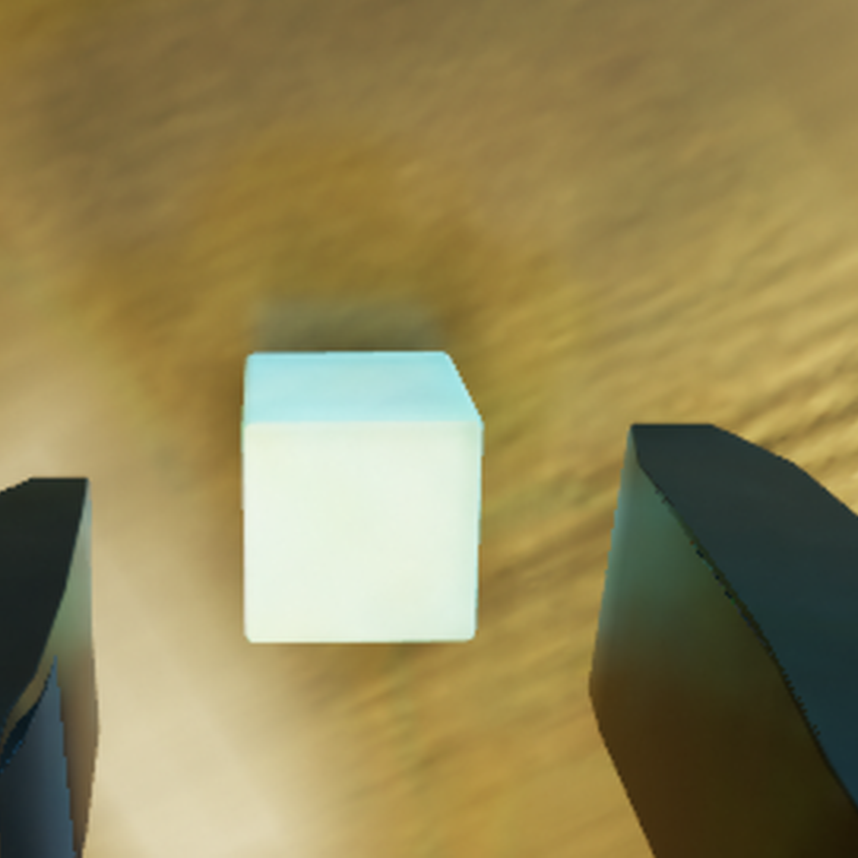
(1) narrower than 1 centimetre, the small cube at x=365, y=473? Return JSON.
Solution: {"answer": false}
